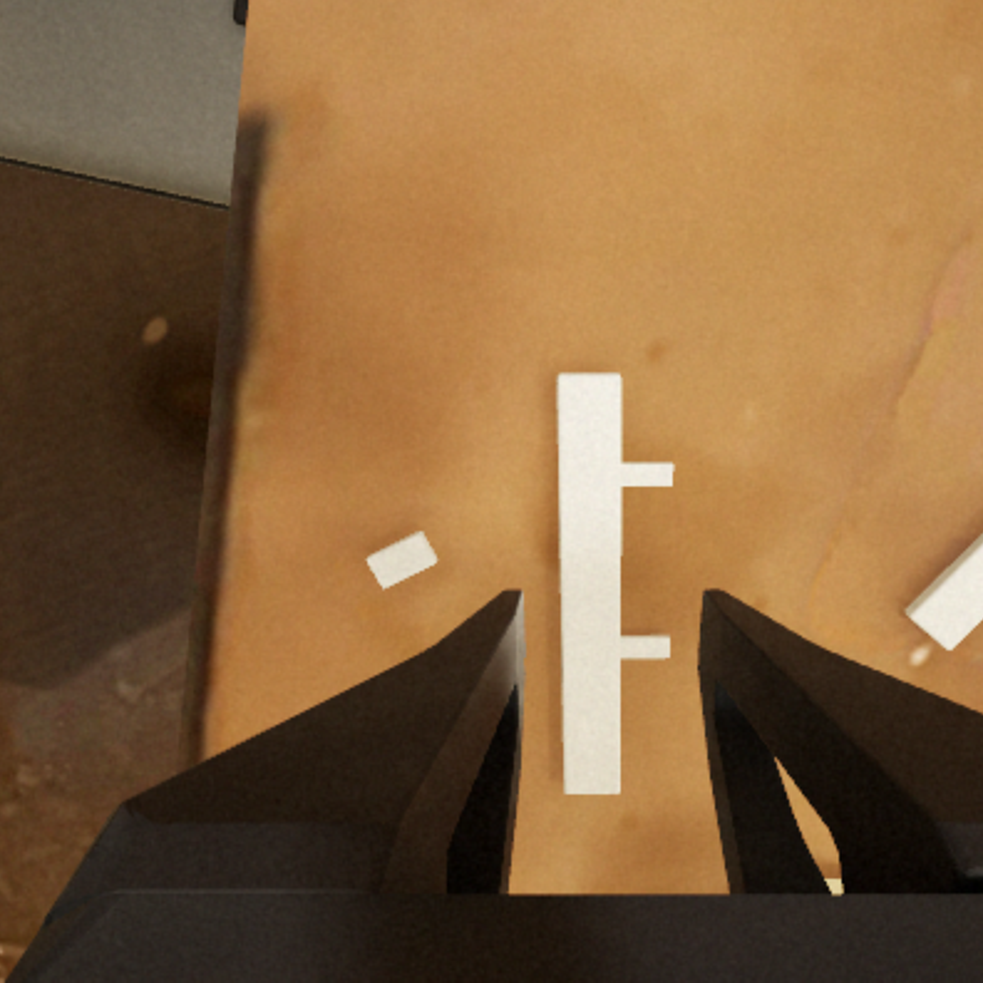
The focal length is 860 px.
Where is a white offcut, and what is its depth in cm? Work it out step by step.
Position in the image: (388, 569)
Endpoints: (375, 573), (430, 546)
Span in the image = √((430 − 375)² + (573 − 546)²) = 61 px
Real span ≈ 1.2 cm
Depth = focal length × real span ÷ span in the image = 860 × 1.2 ÷ 61 = 16.9 cm
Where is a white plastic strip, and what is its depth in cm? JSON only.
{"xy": [599, 400], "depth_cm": 15.6}
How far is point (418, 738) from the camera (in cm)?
6.6
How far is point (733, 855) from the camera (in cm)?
10.6
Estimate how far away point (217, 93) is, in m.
0.696
